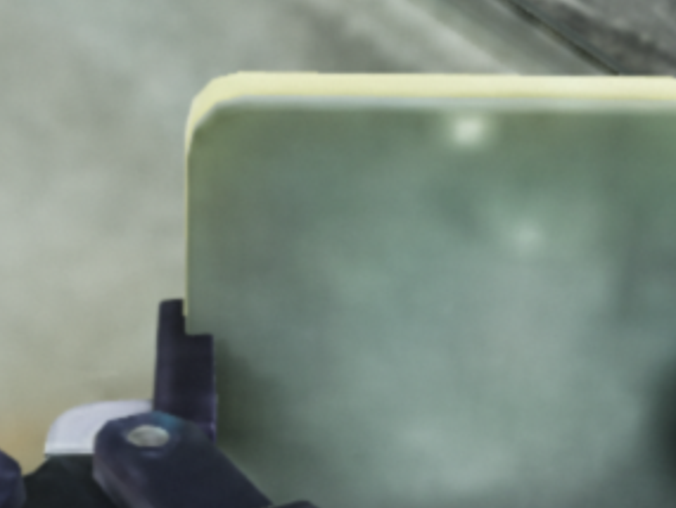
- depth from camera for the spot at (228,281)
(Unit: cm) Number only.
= 14.6
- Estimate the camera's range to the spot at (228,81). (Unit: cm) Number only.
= 15.2
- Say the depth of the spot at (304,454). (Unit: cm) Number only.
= 15.6
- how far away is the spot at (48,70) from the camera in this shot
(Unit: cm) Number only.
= 35.7
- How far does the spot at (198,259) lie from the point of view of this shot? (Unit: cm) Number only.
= 14.5
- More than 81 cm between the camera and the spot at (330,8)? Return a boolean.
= False
